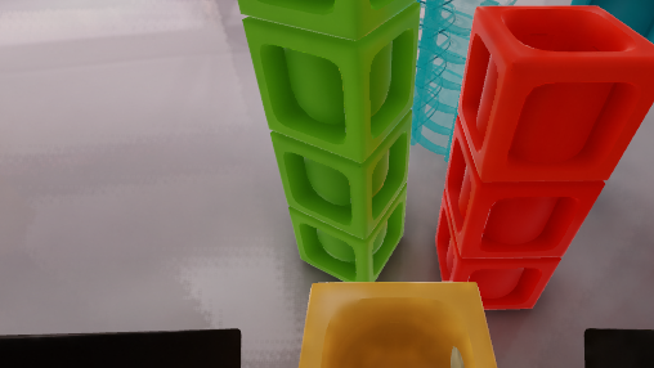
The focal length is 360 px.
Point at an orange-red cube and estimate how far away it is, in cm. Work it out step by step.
Location: (515, 211)
Edges: (445, 180), (574, 238)
Apparent span = √((574 - 445)² + (238 - 180)²) = 141 px
Real span ≈ 5.8 cm
Distance = focal length × real span / apparent span = 360 × 5.8 / 141 = 14.8 cm
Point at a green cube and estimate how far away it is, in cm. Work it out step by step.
Location: (336, 113)
Edges: (260, 94), (415, 79)
Apparent span = √((415 - 260)² + (94 - 79)²) = 156 px
Real span ≈ 5.9 cm
Distance = focal length × real span / apparent span = 360 × 5.9 / 156 = 13.6 cm
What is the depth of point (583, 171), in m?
0.117
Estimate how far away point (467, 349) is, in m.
0.082
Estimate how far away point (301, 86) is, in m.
0.123
